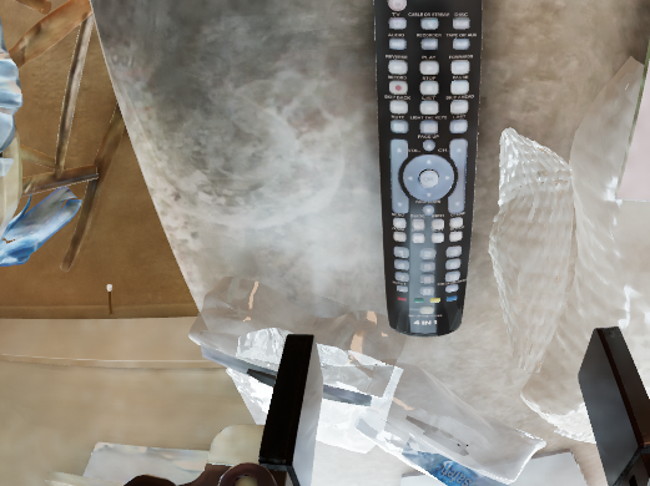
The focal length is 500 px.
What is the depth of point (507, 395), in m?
0.374
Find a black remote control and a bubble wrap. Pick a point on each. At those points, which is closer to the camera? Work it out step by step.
Black remote control: pixel (431, 29), depth: about 21.2 cm
Bubble wrap: pixel (542, 213), depth: about 25.4 cm
Compare the depths: 21.2 < 25.4
Closer: black remote control
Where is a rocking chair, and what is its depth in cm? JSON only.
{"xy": [69, 18], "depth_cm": 48.8}
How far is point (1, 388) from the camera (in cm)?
90.1
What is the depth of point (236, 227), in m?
0.289
